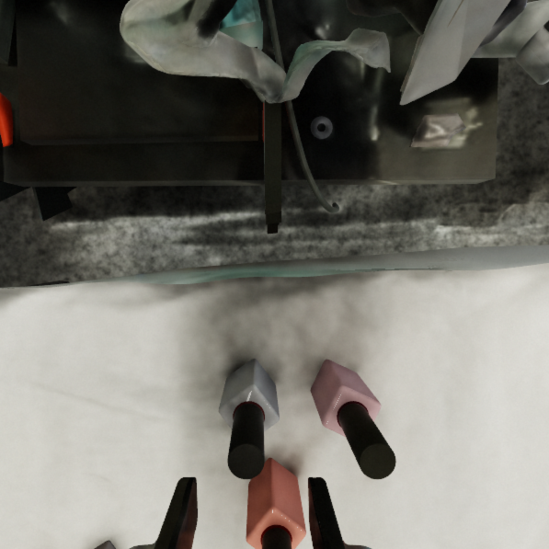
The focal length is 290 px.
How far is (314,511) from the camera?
115 mm

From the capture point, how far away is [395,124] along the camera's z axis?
0.918ft

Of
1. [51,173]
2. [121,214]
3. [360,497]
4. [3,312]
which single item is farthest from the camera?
[121,214]

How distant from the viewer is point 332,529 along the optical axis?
0.106 m

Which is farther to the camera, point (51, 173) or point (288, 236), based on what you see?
point (288, 236)

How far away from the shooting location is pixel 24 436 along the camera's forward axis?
0.212 metres

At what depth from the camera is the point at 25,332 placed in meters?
0.204

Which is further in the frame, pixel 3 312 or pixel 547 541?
pixel 547 541

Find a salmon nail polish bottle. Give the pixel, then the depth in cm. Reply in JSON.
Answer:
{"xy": [279, 507], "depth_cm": 18.4}

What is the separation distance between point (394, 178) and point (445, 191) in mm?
891

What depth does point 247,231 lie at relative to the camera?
994 mm

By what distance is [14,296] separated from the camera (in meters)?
0.201

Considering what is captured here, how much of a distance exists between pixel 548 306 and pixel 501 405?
78 mm

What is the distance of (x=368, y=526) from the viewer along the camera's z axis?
0.233 metres

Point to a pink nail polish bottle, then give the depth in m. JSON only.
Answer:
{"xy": [334, 387], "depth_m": 0.183}

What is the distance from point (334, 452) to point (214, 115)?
291mm

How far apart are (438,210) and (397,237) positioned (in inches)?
6.51

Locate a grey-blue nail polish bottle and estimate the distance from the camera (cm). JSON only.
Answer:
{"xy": [257, 384], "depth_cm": 17.7}

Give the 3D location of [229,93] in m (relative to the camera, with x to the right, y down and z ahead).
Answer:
(-0.041, -0.164, 0.253)

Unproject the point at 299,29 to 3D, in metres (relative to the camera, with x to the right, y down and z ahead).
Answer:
(0.023, -0.231, 0.265)
